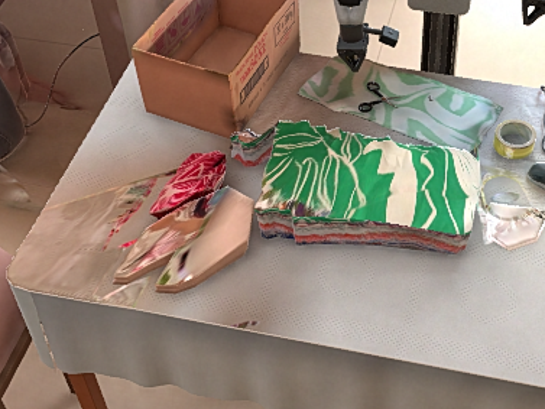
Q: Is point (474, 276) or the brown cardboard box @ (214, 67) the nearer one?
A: point (474, 276)
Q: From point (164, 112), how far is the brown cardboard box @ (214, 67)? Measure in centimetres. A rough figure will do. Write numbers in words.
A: twenty-two centimetres
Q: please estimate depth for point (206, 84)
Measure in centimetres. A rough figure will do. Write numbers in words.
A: two hundred thirty-seven centimetres
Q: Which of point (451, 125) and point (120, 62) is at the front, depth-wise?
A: point (451, 125)
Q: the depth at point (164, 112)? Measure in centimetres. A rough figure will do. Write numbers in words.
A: two hundred fifty-three centimetres
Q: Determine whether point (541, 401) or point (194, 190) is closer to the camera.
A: point (541, 401)
